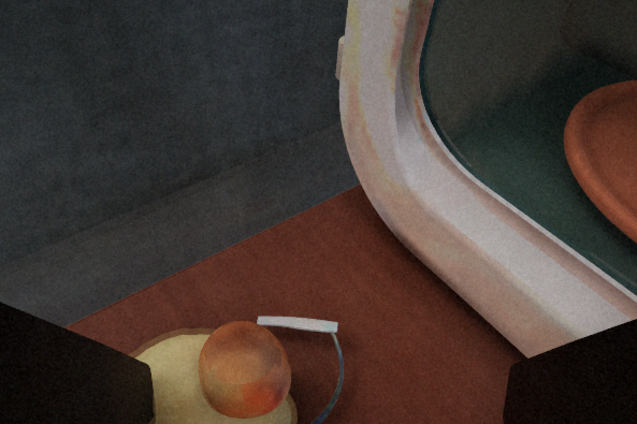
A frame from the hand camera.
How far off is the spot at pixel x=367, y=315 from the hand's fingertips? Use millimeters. 47 mm
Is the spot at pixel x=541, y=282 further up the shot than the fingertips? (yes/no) Yes
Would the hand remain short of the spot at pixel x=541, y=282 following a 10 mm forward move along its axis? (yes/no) Yes
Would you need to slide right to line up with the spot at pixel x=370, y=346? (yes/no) Yes
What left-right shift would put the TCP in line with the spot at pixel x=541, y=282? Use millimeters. 47 mm to the right
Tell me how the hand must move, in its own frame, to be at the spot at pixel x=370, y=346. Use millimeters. 11 mm to the right, 14 mm down, 37 mm forward
